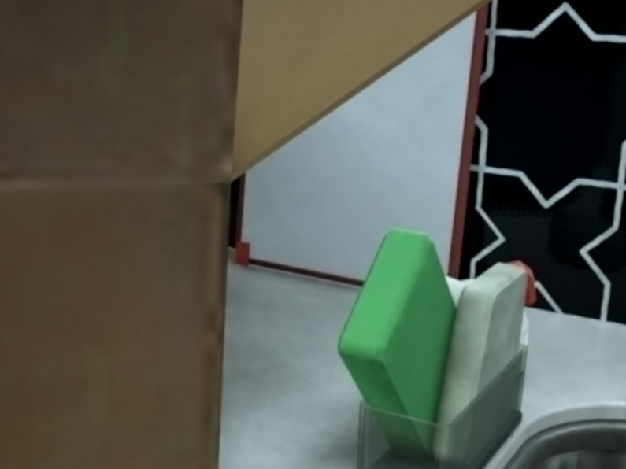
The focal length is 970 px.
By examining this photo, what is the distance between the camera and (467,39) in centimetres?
72.2

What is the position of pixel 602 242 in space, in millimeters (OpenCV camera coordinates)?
(217, 6, 722)

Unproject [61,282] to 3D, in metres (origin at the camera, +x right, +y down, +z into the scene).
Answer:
(-0.100, 0.019, 0.388)

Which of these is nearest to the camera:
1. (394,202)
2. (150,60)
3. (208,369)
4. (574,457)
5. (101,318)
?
(150,60)

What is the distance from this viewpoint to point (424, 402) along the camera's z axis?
473 mm

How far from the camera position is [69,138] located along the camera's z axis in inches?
14.62

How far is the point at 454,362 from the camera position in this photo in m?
0.486

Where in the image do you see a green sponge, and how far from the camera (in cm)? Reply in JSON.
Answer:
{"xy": [398, 320], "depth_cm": 42.6}

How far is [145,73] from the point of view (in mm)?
374

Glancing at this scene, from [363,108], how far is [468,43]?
0.326ft

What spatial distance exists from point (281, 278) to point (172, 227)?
16.21 inches

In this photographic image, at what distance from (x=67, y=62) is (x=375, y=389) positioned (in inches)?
7.76

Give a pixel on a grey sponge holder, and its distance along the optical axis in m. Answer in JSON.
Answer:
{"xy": [494, 417], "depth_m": 0.506}

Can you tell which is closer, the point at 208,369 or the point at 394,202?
the point at 208,369

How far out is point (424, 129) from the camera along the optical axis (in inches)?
29.41

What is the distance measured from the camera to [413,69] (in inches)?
29.35

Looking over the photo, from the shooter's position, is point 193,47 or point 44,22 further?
point 193,47

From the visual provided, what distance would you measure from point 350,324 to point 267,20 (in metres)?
0.220

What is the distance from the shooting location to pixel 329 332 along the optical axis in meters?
0.694
